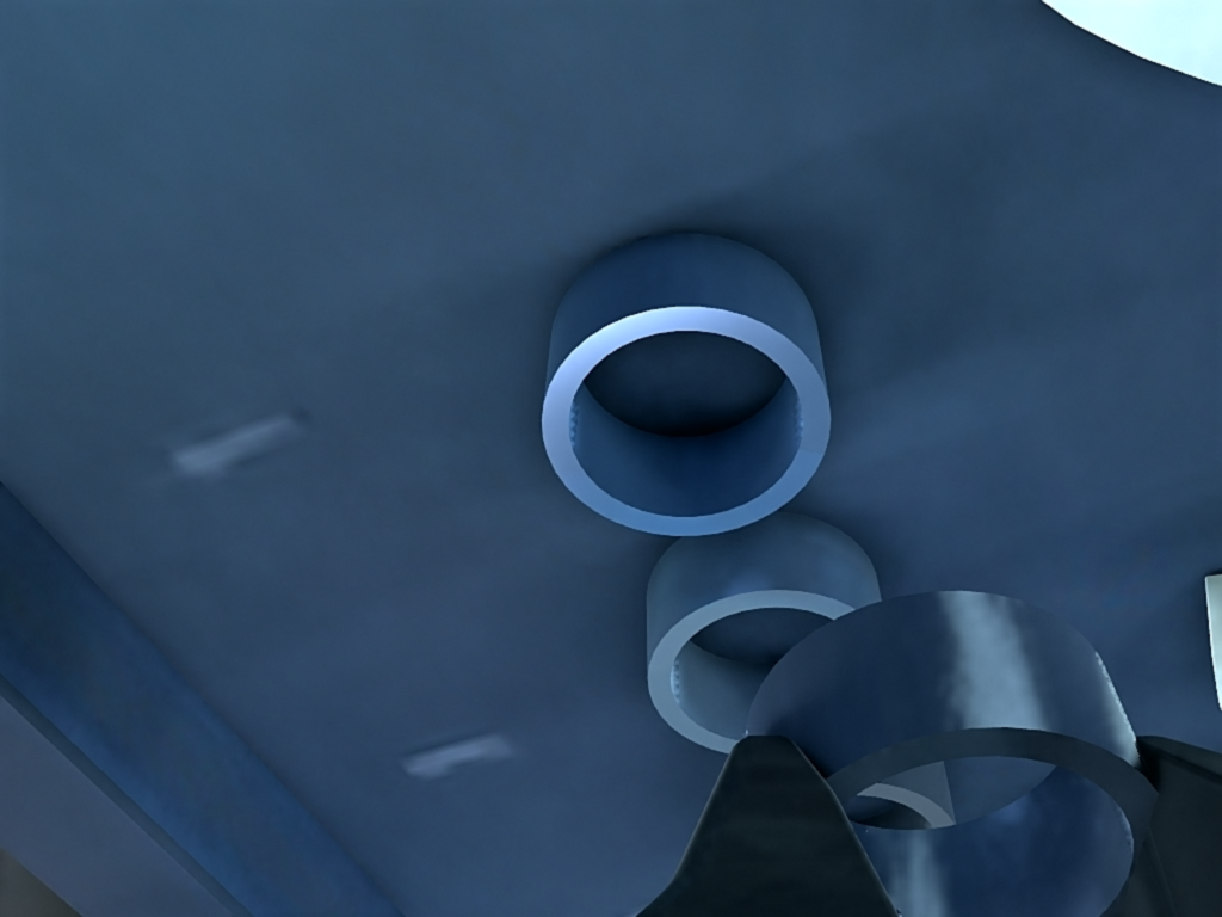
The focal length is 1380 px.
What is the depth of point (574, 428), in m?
0.116
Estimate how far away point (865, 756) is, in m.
0.074
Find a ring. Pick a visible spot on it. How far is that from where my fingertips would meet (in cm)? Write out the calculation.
Where the fingertips would meet: at (940, 829), depth ≈ 8.6 cm
Ring: at (733, 466), depth ≈ 12.2 cm
Forward = object depth − fingertip depth = 12.2 − 8.6 = 3.6 cm
Right of the fingertips ≈ -1.0 cm
Down from the fingertips ≈ -2.2 cm
Total distance = √(forward² + right² + down²) = √(3.6² + (-1.0)² + (-2.2)²) = 4.3 cm
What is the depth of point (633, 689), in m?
0.150
